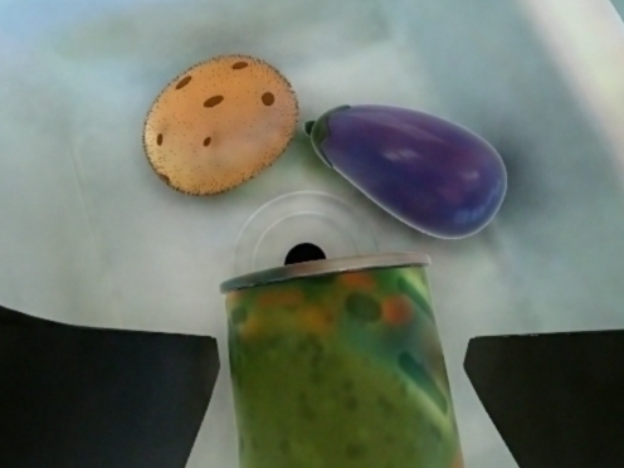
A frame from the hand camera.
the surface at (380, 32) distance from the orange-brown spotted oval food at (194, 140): 10.5 cm.
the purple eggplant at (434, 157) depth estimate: 11.2 cm.
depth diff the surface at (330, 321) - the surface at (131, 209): -6.9 cm.
